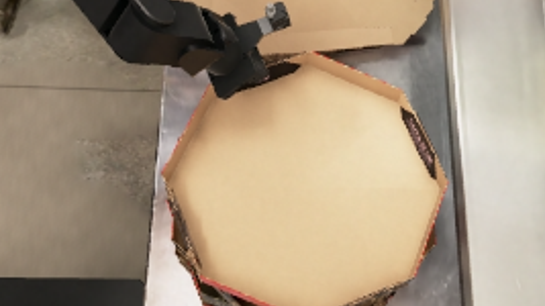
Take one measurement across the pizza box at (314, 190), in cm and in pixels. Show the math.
Actual span ≈ 36.6 cm
Edge pixels: (181, 135), (428, 238)
Span in pixels = √((428 − 181)² + (238 − 135)²) = 268 px
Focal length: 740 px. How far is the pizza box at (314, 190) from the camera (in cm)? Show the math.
Depth = focal length × actual span / span in pixels = 740 × 36.6 / 268 = 101.1 cm
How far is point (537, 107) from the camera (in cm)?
114.4
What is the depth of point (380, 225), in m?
1.009
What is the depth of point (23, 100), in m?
2.159
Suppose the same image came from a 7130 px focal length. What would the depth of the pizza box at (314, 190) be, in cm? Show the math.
Depth = focal length × actual span / span in pixels = 7130 × 36.6 / 268 = 973.7 cm
